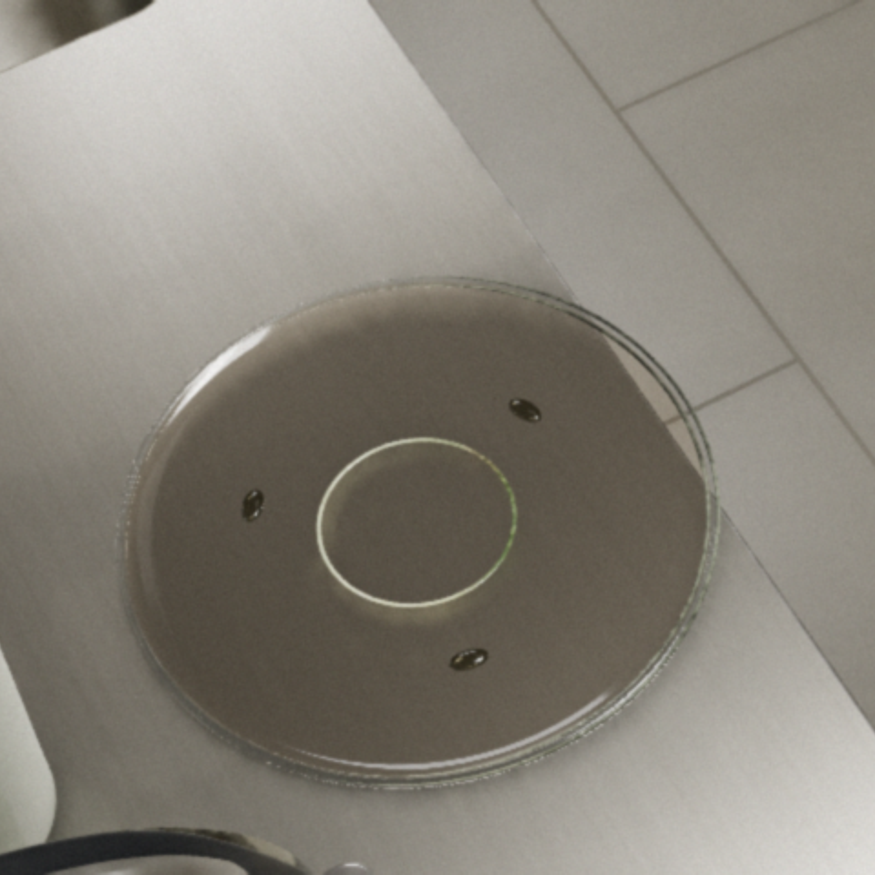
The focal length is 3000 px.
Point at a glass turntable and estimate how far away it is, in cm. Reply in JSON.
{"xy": [467, 509], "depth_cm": 131.0}
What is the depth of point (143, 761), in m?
1.256
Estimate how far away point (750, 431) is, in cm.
237.7
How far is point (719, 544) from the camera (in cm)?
129.4
